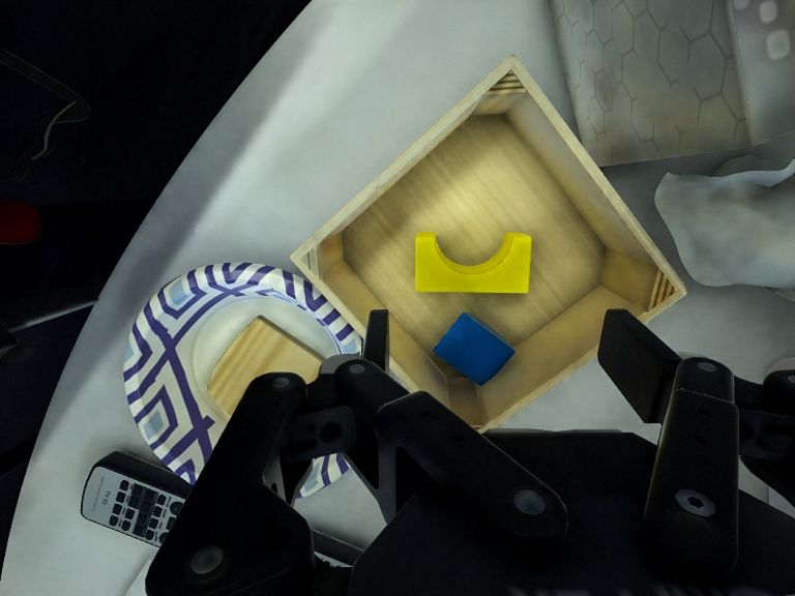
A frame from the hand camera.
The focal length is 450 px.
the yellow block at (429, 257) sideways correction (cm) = left by 1.9
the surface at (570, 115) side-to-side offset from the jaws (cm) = right by 5.9
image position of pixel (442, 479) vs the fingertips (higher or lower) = lower
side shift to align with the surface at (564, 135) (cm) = right by 3.6
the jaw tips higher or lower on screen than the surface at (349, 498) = higher
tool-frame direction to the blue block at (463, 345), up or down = down
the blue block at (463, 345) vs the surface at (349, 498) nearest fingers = blue block at (463, 345)
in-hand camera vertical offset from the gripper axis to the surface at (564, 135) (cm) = up by 6.3
